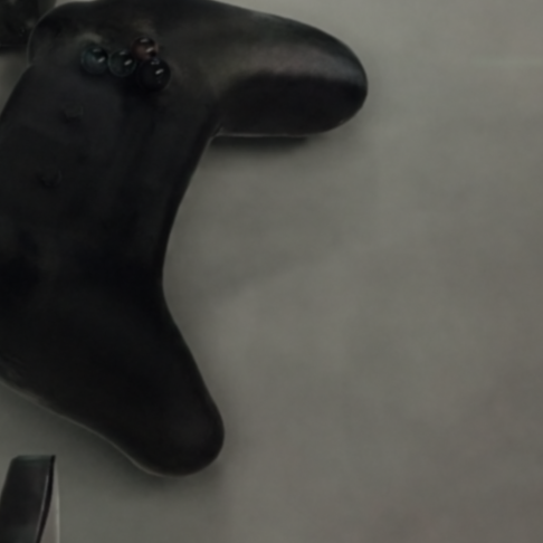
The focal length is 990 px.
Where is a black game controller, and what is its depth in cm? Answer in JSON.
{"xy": [133, 117], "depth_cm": 30.7}
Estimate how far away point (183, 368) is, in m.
0.284
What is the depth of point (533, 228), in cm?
33.1
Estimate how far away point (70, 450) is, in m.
0.316
